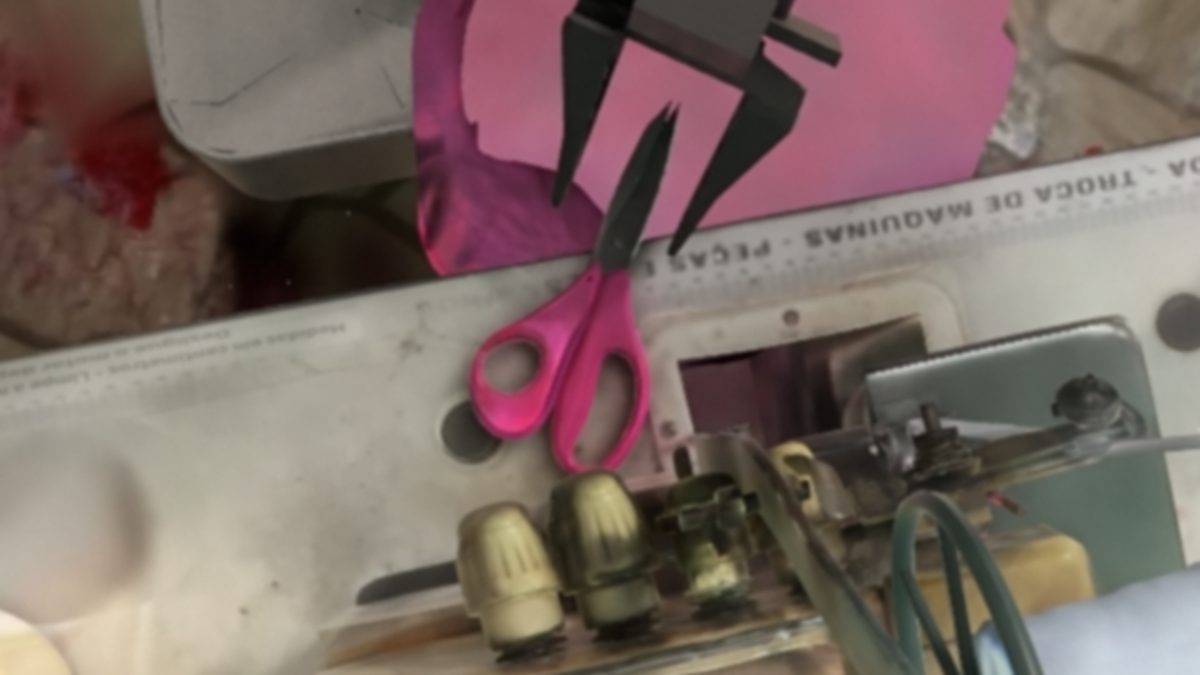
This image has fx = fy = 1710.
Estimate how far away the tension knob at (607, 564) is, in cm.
51.4
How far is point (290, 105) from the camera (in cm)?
117.9
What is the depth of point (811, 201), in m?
0.827
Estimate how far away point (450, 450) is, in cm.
69.4
